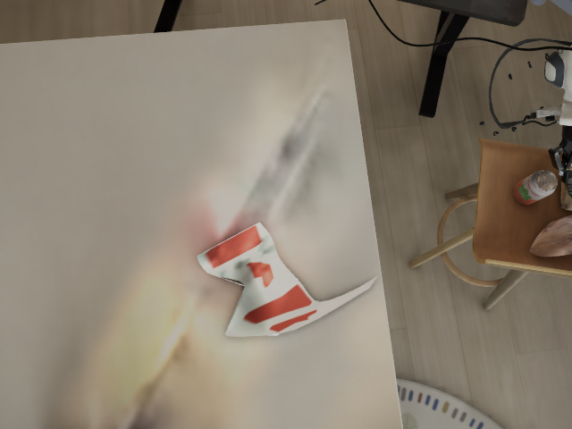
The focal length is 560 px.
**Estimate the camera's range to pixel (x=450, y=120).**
Approximately 220 centimeters

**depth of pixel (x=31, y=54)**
Approximately 122 centimeters

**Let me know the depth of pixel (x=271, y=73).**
Approximately 122 centimeters

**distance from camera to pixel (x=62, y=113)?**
Approximately 119 centimeters

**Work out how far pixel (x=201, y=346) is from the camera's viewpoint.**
Approximately 107 centimeters

